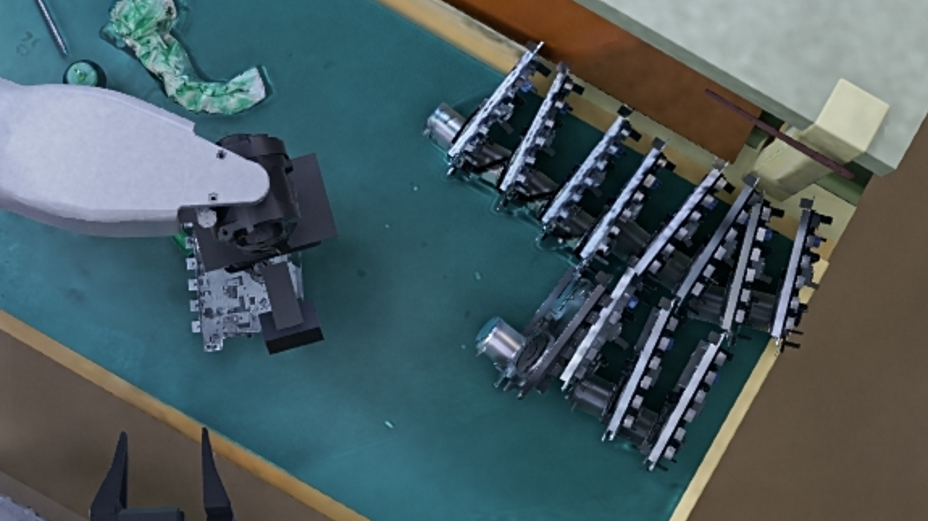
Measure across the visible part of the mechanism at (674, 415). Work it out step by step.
Actual size ~ 11.4 cm
Edges: (640, 453), (731, 353)
Apparent size = sqrt((731 - 640)**2 + (453 - 353)**2) = 135 px
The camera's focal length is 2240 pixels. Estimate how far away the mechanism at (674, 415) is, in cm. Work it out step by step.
Distance = focal length * actual size / apparent size = 2240 * 11.4 / 135 = 189.2 cm
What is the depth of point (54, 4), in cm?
184.7
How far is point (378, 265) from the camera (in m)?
1.845
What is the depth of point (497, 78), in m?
1.861
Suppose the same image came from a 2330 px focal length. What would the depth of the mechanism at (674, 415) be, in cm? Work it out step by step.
Distance = focal length * actual size / apparent size = 2330 * 11.4 / 135 = 196.8 cm
